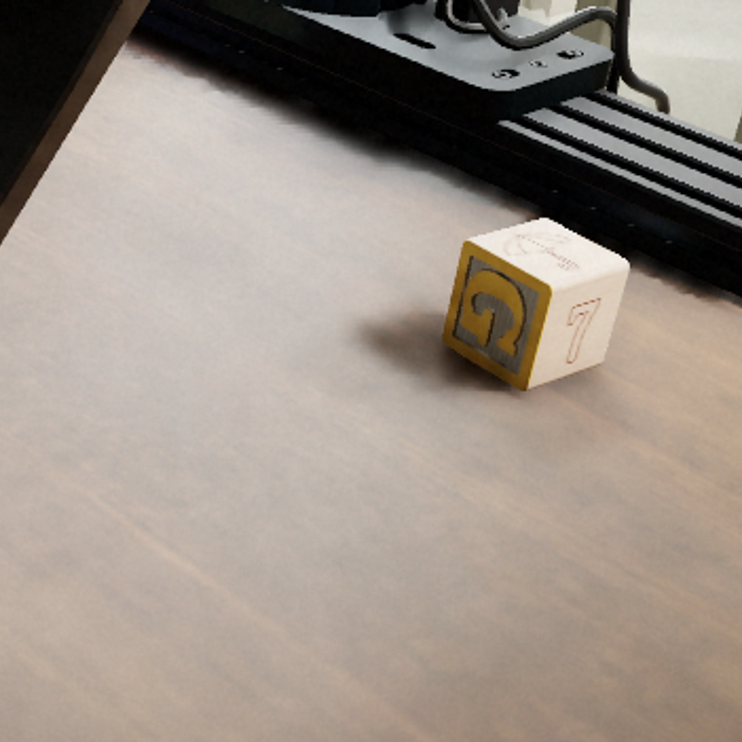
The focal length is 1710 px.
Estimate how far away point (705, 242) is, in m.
0.495
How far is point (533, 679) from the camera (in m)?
0.334
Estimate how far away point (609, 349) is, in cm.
45.4
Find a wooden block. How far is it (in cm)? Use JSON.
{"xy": [521, 273], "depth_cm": 41.8}
